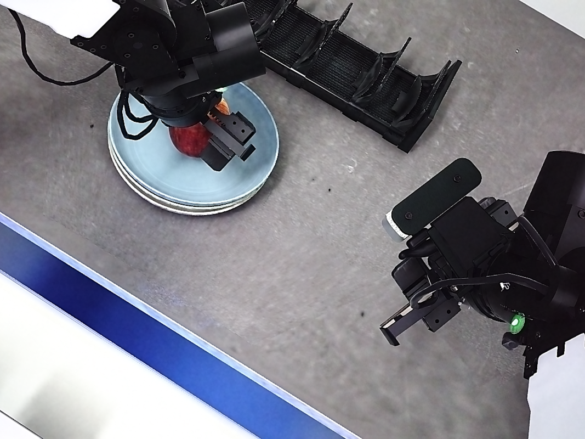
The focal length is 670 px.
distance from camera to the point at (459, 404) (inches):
29.7
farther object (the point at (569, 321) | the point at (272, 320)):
point at (272, 320)
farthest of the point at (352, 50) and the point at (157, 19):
point at (352, 50)
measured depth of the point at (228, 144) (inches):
25.7
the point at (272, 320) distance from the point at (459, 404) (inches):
9.0
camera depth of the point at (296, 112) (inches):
34.7
